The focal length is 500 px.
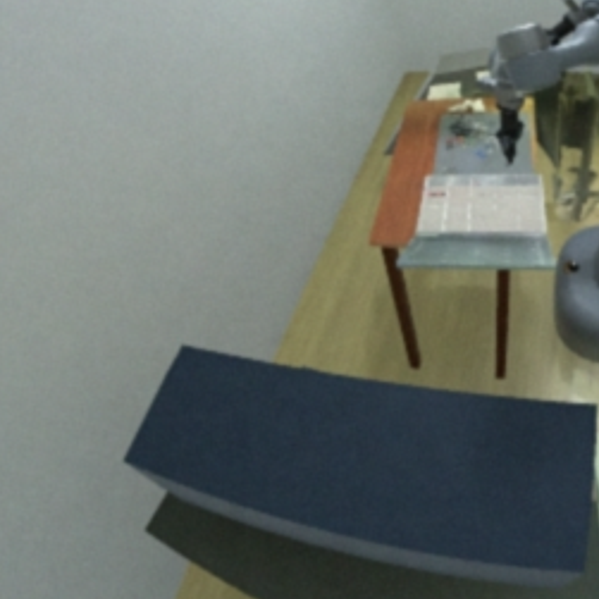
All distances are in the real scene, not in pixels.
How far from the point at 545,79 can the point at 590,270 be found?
109.9 centimetres

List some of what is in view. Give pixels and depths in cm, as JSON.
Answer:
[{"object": "clear storage box", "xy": [507, 235], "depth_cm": 113.1}]

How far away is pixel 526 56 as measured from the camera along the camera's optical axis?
0.684 meters

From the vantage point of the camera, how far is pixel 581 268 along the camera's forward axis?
1579mm

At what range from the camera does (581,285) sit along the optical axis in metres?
1.539

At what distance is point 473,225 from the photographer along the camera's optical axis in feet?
3.963

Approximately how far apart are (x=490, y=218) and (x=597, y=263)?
2.078 feet

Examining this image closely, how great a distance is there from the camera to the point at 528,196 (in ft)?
3.884

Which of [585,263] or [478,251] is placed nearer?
[478,251]

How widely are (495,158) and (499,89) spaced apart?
1.135 feet

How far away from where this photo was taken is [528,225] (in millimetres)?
1151

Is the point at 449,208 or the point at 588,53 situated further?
the point at 449,208

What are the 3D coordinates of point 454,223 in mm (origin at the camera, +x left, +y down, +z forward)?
(-392, -191, 1221)

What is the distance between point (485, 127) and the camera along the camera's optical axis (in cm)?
147.8

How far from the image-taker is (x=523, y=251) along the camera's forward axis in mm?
1025

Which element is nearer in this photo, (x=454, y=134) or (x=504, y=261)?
(x=504, y=261)

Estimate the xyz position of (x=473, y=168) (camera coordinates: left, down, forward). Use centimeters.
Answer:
(-50.7, -38.2, 137.5)

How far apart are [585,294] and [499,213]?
585 mm
